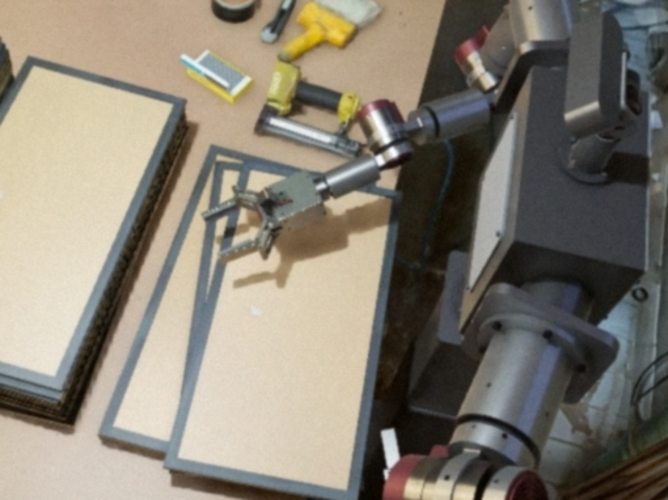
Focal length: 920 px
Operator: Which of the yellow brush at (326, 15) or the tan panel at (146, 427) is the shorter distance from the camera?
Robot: the tan panel
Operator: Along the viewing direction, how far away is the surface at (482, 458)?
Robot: approximately 1.00 metres
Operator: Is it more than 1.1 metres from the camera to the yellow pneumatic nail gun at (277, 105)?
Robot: yes
